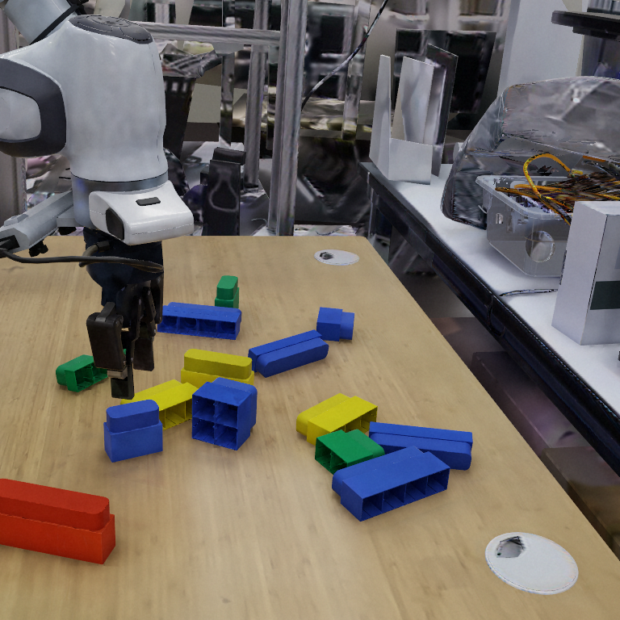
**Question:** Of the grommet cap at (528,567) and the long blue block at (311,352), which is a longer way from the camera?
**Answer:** the long blue block

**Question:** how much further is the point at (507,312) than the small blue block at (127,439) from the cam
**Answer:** roughly 0.409 meters

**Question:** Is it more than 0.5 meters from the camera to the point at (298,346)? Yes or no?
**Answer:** yes

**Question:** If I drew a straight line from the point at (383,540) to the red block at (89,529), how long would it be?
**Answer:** roughly 0.302 meters

